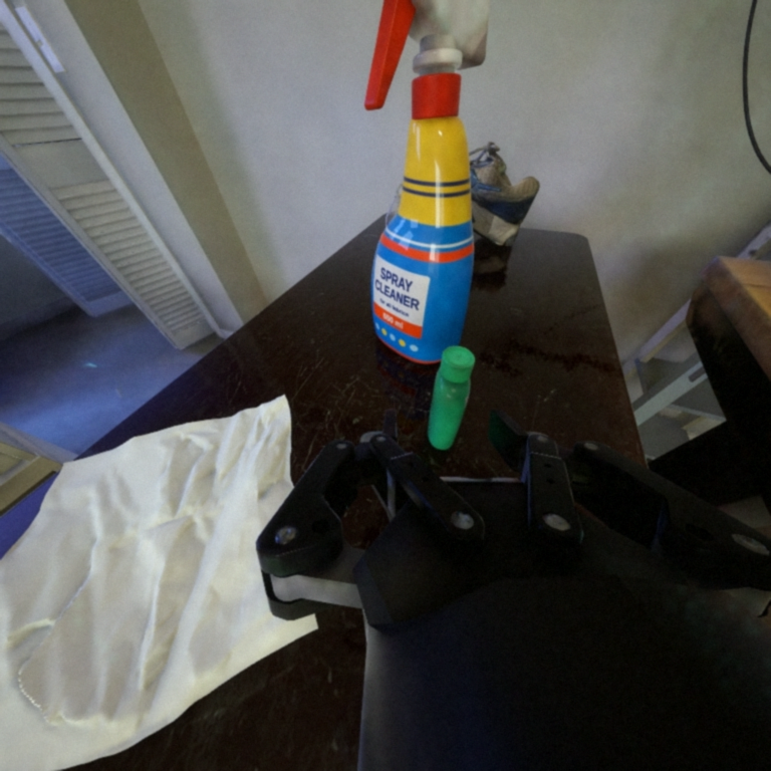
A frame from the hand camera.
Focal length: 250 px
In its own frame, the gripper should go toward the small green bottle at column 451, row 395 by 7 millimetres to the right and 16 millimetres up.
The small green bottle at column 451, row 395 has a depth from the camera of 171 millimetres.
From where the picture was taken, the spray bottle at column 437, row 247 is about 199 millimetres away.
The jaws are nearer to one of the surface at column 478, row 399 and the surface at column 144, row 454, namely the surface at column 478, row 399.
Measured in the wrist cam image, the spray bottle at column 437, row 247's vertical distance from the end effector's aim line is 120 millimetres up.
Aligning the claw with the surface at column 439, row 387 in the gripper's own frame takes 0 millimetres to the left and 19 millimetres up.
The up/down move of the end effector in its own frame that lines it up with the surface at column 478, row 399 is 19 millimetres down.
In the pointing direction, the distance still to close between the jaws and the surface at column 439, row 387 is 13 millimetres.
